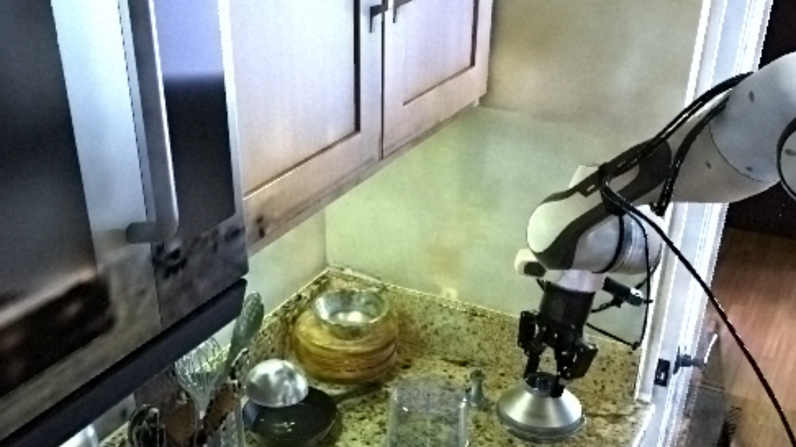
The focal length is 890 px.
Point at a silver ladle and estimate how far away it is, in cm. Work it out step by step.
Position in the image: (259, 383)
Edges: (274, 360), (274, 407)
Size in pixels = 407 - 360 = 47 px
Real size: about 6.6 cm
Depth = focal length * real size / size in pixels = 890 * 6.6 / 47 = 125.0 cm
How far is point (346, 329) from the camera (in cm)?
155.1
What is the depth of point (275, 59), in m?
0.912
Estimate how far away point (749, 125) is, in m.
0.907
